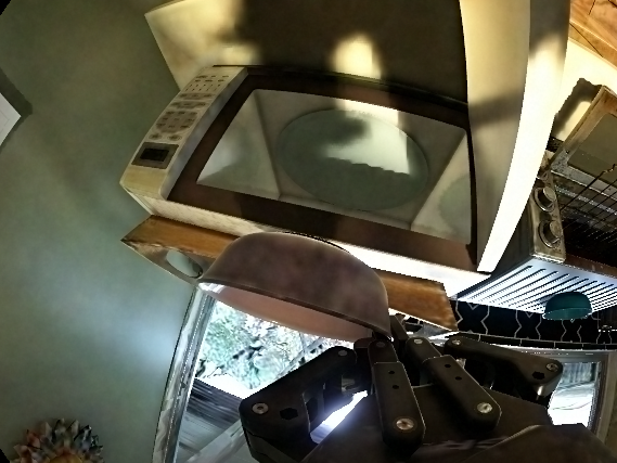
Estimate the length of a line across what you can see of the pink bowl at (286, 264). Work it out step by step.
Actual size: about 8.7 cm
Edges: (217, 258), (388, 307)
Size in pixels = sqrt((388 - 217)^2 + (307 - 258)^2) = 178 px
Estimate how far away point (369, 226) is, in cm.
30.3
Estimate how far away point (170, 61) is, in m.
0.432
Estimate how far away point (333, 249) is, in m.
0.123
